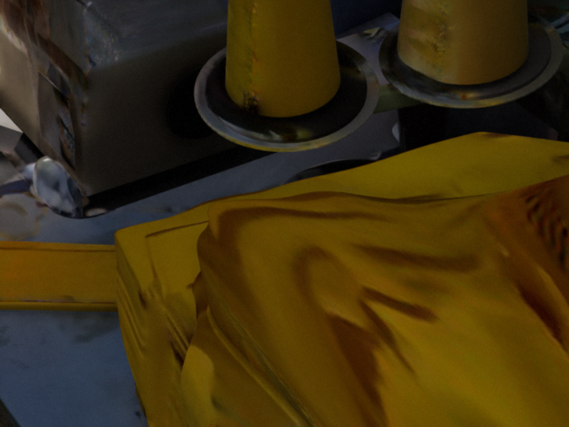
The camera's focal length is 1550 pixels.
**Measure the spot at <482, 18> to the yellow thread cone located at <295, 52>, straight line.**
~12 cm

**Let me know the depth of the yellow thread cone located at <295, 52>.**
~94 cm

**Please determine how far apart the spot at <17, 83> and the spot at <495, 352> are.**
~58 cm

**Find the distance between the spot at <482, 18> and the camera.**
~97 cm

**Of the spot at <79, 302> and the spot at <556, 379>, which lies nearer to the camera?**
the spot at <556, 379>

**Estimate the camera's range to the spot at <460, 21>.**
~97 cm

